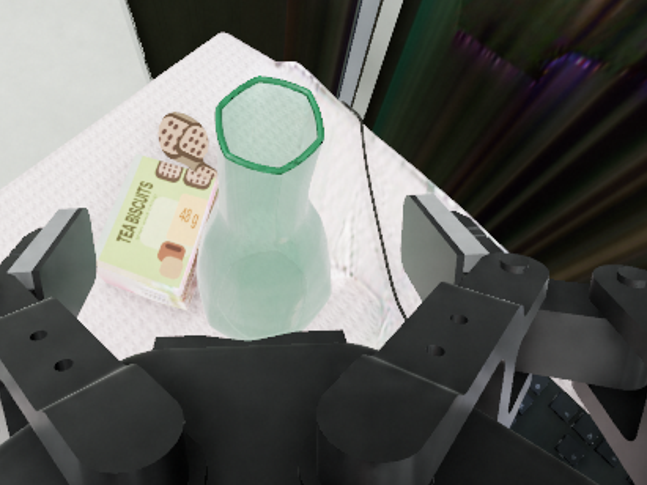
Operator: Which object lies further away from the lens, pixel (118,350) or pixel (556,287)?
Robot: pixel (118,350)
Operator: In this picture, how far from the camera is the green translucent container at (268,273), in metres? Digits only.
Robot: 0.288
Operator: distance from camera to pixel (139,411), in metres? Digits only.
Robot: 0.061
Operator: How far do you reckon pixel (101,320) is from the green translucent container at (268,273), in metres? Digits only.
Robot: 0.209
